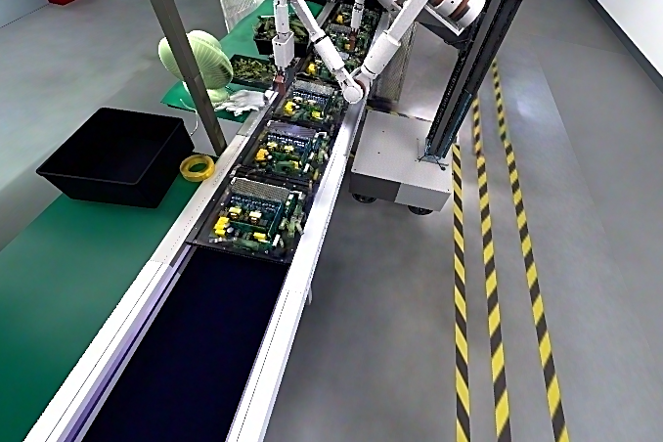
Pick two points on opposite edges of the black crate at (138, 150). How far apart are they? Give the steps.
Physical span ≈ 30.7 cm
Opposite edges: (109, 203), (122, 109)
Span in pixels = sqrt((122 - 109)^2 + (203 - 109)^2) = 95 px
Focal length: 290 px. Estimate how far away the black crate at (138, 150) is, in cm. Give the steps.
Depth = focal length * physical span / span in pixels = 290 * 30.7 / 95 = 93.7 cm
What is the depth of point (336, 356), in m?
1.370
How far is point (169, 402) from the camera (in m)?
0.672
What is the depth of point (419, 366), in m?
1.391
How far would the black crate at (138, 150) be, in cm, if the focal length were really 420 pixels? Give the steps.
Depth = focal length * physical span / span in pixels = 420 * 30.7 / 95 = 135.7 cm
